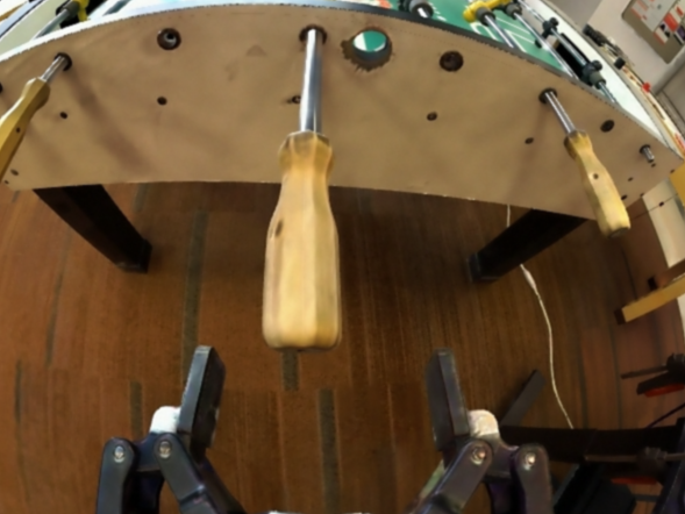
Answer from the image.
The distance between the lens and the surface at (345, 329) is 97 cm.
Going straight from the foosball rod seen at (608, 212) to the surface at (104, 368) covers 125 cm.
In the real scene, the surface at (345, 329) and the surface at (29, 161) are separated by 95 cm, point to point.
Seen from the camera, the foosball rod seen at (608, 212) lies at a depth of 22 cm.
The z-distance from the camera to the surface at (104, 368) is 76 cm.
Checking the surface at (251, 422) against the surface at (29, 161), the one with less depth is the surface at (29, 161).
